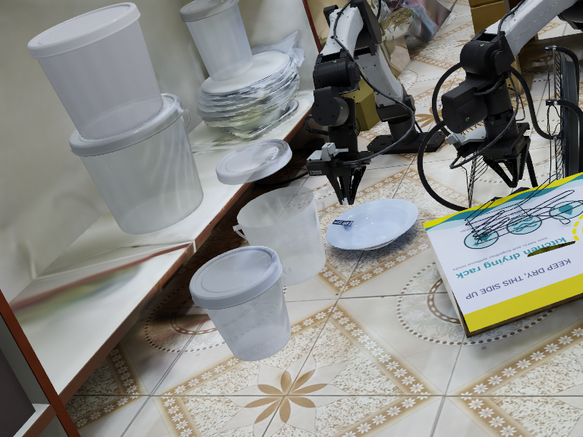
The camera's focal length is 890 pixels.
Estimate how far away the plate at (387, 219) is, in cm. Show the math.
Actual span ≈ 19.8 cm
Opposite edges: (327, 240), (418, 210)
Apparent span = sqrt((418 - 327)^2 + (240 - 210)^2) = 96 px
Distance = focal length * actual span / apparent span = 890 * 19.8 / 96 = 183.6 cm
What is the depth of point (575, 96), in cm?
171.1
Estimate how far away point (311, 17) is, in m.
2.242
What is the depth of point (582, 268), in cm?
138.3
